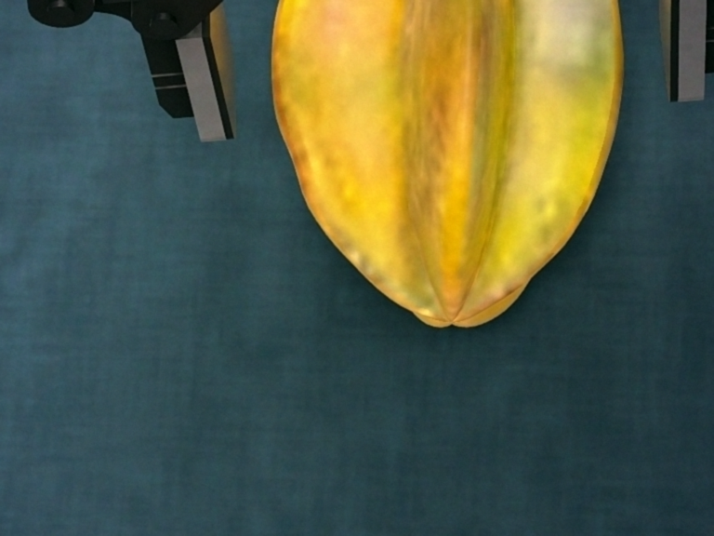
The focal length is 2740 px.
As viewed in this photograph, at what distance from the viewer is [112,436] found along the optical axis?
56.6 cm

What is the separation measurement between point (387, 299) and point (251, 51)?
0.211 ft

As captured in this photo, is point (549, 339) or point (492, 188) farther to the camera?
point (549, 339)

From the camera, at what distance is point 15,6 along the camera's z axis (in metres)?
0.601

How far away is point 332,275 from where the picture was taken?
1.881 feet

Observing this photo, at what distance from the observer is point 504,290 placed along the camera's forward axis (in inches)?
21.09

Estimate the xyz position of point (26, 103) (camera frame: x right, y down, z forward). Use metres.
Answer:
(-0.071, -0.035, 0.593)

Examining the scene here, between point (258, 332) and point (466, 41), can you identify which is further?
point (258, 332)

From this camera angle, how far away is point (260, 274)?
1.886ft

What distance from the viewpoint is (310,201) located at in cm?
53.8

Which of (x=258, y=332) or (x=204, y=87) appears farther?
(x=258, y=332)

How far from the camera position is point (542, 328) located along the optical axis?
22.27 inches

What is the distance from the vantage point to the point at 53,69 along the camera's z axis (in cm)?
59.5

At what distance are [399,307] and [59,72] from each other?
3.64 inches

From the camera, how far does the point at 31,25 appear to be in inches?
23.59

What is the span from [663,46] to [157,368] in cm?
12.4

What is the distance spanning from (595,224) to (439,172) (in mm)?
68

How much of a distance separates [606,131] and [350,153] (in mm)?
50

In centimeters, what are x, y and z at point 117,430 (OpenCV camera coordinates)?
(-4.9, 3.3, 56.6)

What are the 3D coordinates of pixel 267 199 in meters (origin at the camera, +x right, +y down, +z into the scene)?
(-0.019, -0.014, 0.581)

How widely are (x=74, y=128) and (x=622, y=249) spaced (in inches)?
4.74
